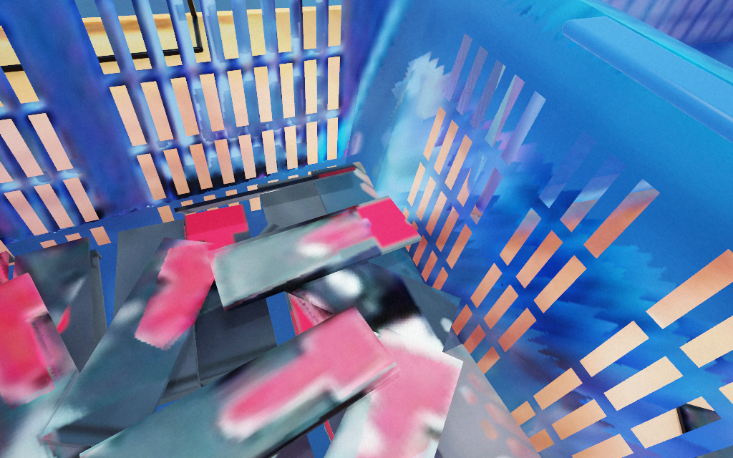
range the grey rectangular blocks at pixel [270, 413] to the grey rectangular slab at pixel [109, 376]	4.0 centimetres
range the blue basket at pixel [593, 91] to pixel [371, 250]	6.9 centimetres
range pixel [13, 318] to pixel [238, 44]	9.5 centimetres
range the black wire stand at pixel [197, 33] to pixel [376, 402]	26.0 centimetres
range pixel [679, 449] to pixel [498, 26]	9.4 centimetres
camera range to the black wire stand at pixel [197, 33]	25.4 centimetres
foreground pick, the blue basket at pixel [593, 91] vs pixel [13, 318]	the blue basket at pixel [593, 91]
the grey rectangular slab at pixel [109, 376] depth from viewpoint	9.1 centimetres
